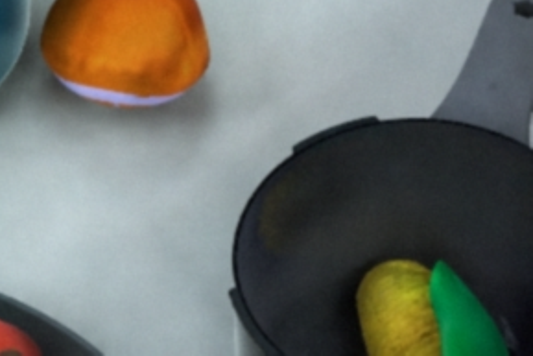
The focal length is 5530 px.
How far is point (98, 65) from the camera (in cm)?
178.3
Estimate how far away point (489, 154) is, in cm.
169.9
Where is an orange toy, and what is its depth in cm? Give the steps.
Pixel: (152, 17)
Edge pixels: (41, 34), (206, 34)
Span in pixels = 206 - 41 = 165 px
Actual span ~ 5.4 cm
Depth = focal length * actual span / span in pixels = 5530 * 5.4 / 165 = 181.0 cm
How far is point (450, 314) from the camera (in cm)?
169.1
